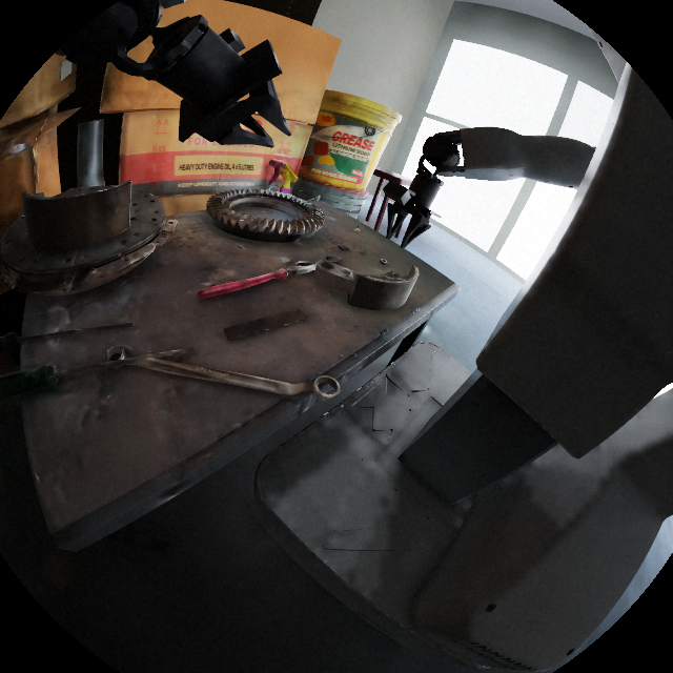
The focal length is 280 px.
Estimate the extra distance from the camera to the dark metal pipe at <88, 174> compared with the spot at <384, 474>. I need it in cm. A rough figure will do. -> Approx. 7 centimeters.
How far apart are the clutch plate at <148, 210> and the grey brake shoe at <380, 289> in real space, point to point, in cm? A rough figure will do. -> Approx. 41 centimeters.
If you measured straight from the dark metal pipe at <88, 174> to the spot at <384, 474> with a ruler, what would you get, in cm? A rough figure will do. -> Approx. 95 centimeters.
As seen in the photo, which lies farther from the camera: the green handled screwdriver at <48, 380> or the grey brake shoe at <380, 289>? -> The grey brake shoe.
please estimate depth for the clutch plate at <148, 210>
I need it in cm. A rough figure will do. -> Approx. 36 centimeters.
